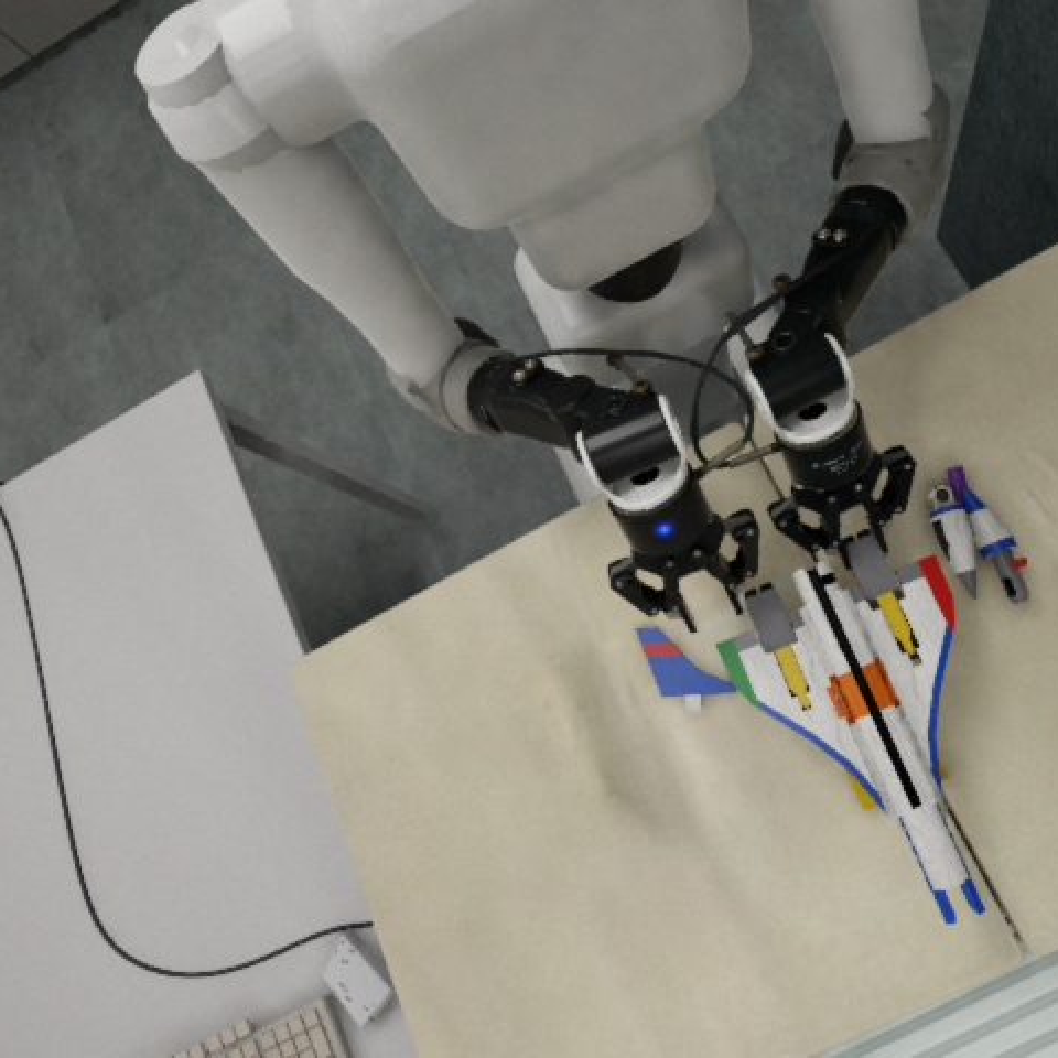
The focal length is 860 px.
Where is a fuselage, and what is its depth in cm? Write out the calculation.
Pixel: (840, 629)
Opposite edges: (810, 570), (951, 888)
Size in the image = √((951 − 810)² + (888 − 570)²) = 348 px
Physical size ≈ 29.5 cm
Distance = focal length × physical size ÷ size in the image = 860 × 29.5 ÷ 348 = 72.9 cm
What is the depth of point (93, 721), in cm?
121.9
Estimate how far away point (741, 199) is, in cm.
202.1
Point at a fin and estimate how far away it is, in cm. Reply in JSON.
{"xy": [673, 662], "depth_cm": 93.0}
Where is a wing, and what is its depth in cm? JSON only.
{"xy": [926, 591], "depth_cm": 79.8}
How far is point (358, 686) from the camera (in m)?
1.008
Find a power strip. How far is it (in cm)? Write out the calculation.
Pixel: (355, 984)
Opposite edges: (333, 955), (383, 1005)
Size in the image = √((383 − 333)² + (1005 − 955)²) = 71 px
Physical size ≈ 8.7 cm
Distance = focal length × physical size ÷ size in the image = 860 × 8.7 ÷ 71 = 105.4 cm
